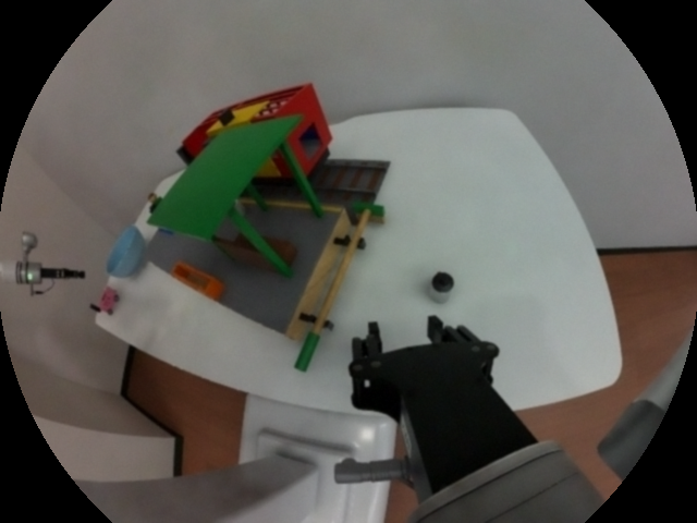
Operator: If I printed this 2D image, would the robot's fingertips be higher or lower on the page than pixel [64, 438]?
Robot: higher
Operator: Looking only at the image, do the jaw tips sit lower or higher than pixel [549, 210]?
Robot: lower
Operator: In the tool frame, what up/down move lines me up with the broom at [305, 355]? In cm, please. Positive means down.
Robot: +4.4
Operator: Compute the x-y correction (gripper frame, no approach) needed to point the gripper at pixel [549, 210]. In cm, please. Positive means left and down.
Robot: [-26.1, -12.0]
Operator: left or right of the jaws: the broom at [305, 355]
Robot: left
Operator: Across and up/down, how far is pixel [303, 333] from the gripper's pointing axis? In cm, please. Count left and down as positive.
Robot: [+10.0, +4.4]
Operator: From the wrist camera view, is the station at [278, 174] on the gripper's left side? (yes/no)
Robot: yes
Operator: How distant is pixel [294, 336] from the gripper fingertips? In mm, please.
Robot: 134
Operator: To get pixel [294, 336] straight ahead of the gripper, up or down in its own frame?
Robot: down
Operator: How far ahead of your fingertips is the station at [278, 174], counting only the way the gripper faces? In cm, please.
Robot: 19.4
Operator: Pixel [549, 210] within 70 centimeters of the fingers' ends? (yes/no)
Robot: yes
